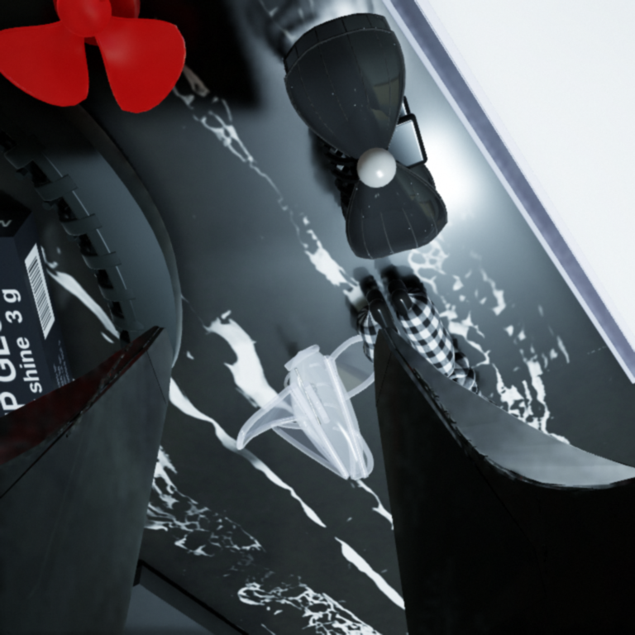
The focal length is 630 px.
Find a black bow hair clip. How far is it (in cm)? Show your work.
Position in the image: (373, 136)
Opposite edges: (329, 19), (395, 253)
Size in the image = √((395 - 329)² + (253 - 19)²) = 243 px
Actual size ≈ 7.1 cm
Depth = focal length · actual size / size in the image = 630 · 7.1 / 243 = 18.4 cm
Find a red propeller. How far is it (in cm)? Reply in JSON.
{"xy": [152, 74], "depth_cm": 17.5}
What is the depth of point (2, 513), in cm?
7.0
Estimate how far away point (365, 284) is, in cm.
24.5
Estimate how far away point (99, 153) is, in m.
0.192
